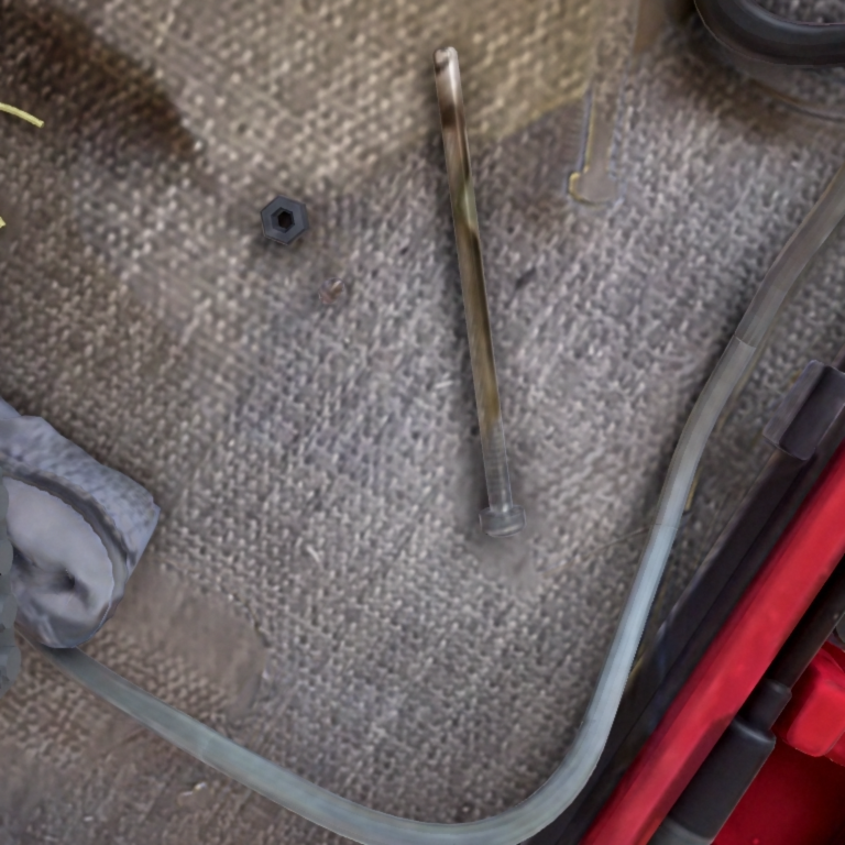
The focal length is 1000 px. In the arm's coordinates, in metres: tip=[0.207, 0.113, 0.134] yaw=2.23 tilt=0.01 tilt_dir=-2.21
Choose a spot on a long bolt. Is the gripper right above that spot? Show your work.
Long bolt: pixel (454, 144)
Where the gripper would land: (462, 423)
Error right in the image ≈ -0.003 m
Error up in the image ≈ 0.042 m
Image right, in the arm's axes = (cos(yaw), sin(yaw)) = (cos(2.23), sin(2.23)) = (-0.612, 0.790)
Image up, in the arm's axes = (-sin(yaw), cos(yaw)) = (-0.790, -0.612)
Move = error right × image right + error up × image up = -0.003 × (-0.612, 0.790) + 0.042 × (-0.790, -0.612) = (-0.031, -0.028) m
Target = tip + move = (0.207, 0.113) + (-0.031, -0.028) = (0.176, 0.085) m
Length of the move = √((-0.031)² + (-0.028)²) = 0.042 m
Lined up (within 0.02 m)? 0.042 ≥ 0.02, so no
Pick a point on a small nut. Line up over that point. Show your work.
Small nut: pixel (293, 232)
Where the gripper would land: (462, 423)
Error right in the image ≈ -0.027 m
Error up in the image ≈ 0.029 m
Image right, in the arm's axes = (cos(yaw), sin(yaw)) = (cos(2.23), sin(2.23)) = (-0.612, 0.790)
Image up, in the arm's axes = (-sin(yaw), cos(yaw)) = (-0.790, -0.612)
Move = error right × image right + error up × image up = -0.027 × (-0.612, 0.790) + 0.029 × (-0.790, -0.612) = (-0.006, -0.039) m
Target = tip + move = (0.207, 0.113) + (-0.006, -0.039) = (0.201, 0.074) m
Length of the move = √((-0.006)² + (-0.039)²) = 0.039 m
Lined up already (within 0.02 m)? 0.039 ≥ 0.02, so no
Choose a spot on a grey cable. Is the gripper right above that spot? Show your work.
Grey cable: pixel (238, 765)
Where the gripper would land: (462, 423)
Error right in the image ≈ -0.026 m
Error up in the image ≈ -0.033 m
Image right, in the arm's axes = (cos(yaw), sin(yaw)) = (cos(2.23), sin(2.23)) = (-0.612, 0.790)
Image up, in the arm's axes = (-sin(yaw), cos(yaw)) = (-0.790, -0.612)
Move = error right × image right + error up × image up = -0.026 × (-0.612, 0.790) + (-0.033) × (-0.790, -0.612) = (0.042, 0.000) m
Target = tip + move = (0.207, 0.113) + (0.042, 0.000) = (0.249, 0.113) m
Length of the move = √(0.042² + 0.000²) = 0.042 m
Lined up (within 0.02 m)? 0.042 ≥ 0.02, so no
